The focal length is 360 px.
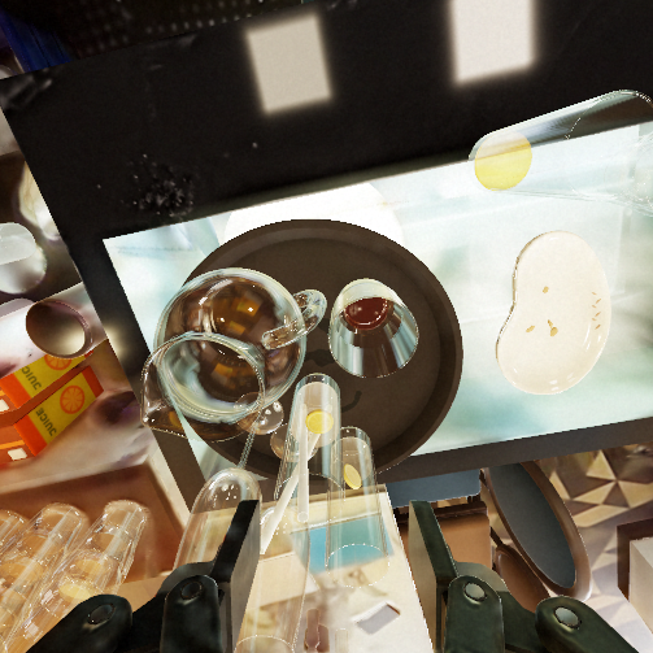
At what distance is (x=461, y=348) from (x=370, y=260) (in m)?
0.149

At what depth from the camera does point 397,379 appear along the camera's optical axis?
1.478 ft

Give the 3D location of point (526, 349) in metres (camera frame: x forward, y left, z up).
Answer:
(0.418, -0.243, -0.025)

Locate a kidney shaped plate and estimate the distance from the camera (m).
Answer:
[575,309], 0.397 m

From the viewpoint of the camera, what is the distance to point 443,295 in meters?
0.387

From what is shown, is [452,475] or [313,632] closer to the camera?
[313,632]

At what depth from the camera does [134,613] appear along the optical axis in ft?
0.293

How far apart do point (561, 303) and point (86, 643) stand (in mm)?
461

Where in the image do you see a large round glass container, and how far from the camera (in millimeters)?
(221, 342), 259 millimeters

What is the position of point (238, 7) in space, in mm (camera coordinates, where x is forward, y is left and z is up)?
(1136, 279, 1055)

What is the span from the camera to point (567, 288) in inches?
15.28

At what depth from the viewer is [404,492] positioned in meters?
1.512

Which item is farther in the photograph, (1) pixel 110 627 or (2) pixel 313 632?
(2) pixel 313 632

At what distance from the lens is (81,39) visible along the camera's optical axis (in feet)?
3.874

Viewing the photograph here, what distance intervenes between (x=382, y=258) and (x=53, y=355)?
42.1 cm

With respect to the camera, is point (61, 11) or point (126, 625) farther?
point (61, 11)

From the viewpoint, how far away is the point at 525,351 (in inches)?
16.49

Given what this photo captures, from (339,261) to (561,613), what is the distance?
1.135 ft

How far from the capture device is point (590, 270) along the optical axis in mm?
373
